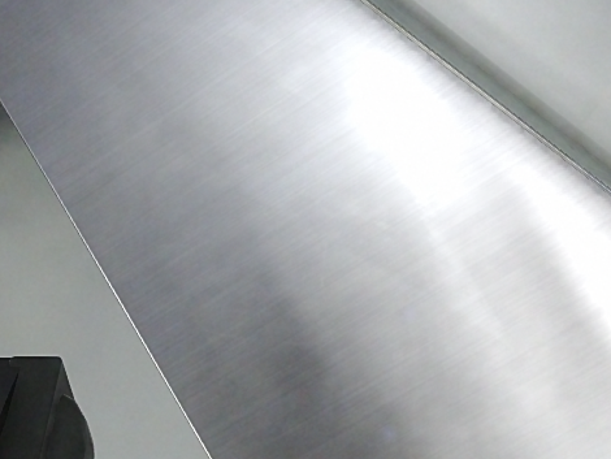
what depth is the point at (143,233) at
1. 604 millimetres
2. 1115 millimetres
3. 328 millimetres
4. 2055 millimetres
3.
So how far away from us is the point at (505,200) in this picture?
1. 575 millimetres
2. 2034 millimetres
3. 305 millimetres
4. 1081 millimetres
3.
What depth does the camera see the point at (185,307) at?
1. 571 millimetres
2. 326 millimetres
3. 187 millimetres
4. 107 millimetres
2.
